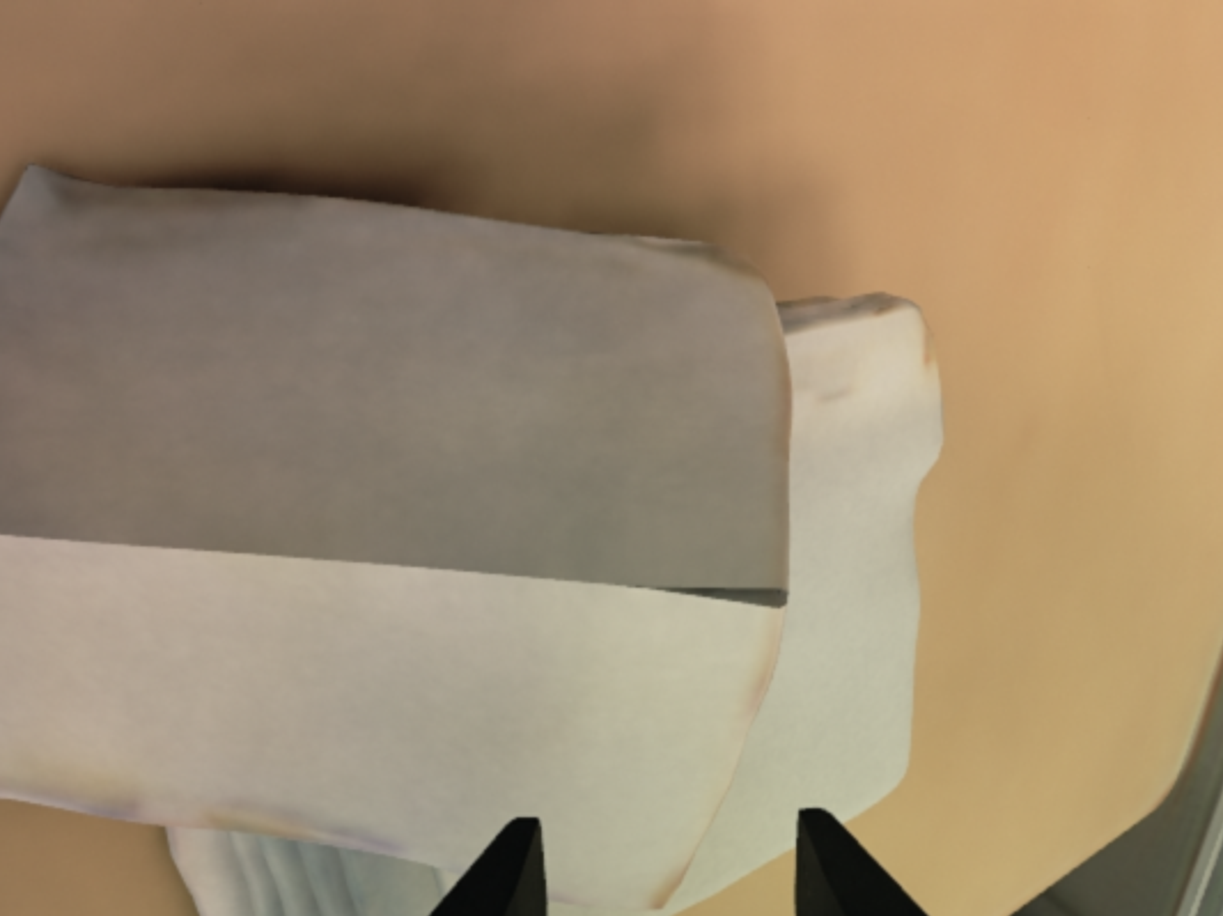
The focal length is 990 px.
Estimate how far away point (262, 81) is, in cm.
20.2
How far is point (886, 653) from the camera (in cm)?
28.4
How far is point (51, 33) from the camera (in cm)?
18.0
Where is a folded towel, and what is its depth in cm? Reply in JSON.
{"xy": [368, 625], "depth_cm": 17.4}
